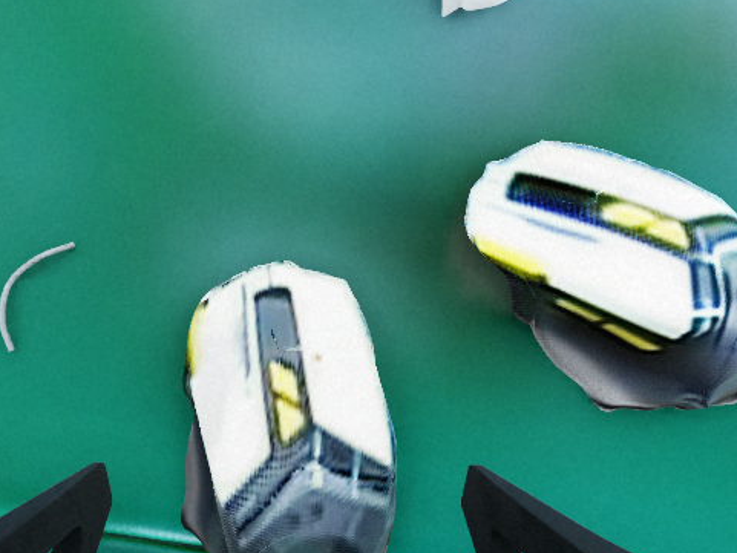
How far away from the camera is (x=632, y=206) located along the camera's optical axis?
0.516 feet

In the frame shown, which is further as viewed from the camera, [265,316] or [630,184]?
[630,184]

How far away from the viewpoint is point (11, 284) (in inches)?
5.01

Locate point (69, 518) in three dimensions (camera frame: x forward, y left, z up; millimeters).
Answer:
(66, 65, -53)

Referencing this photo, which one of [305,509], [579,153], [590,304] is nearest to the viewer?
[305,509]

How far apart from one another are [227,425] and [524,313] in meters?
0.119

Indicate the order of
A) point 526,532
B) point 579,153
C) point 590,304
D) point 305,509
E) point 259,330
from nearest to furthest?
point 526,532, point 305,509, point 259,330, point 590,304, point 579,153

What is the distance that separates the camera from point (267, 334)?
0.123 m

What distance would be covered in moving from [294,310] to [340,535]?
7.1cm

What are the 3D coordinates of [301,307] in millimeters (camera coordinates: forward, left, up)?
(135, 27, -12)

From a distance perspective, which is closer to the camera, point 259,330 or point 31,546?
point 31,546

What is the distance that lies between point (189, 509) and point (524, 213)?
0.163 metres

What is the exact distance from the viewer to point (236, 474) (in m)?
0.101

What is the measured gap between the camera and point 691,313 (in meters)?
0.145

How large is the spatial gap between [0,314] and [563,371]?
221 millimetres

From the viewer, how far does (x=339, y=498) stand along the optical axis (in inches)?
4.22

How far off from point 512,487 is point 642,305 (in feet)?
0.278

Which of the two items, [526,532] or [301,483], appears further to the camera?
[301,483]

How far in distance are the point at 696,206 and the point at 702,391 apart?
2.47 inches

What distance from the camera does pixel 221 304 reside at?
13.2 centimetres

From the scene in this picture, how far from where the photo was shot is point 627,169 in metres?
0.168

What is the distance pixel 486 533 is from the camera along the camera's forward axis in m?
0.094

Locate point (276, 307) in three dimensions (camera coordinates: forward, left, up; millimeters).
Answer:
(132, 35, -12)
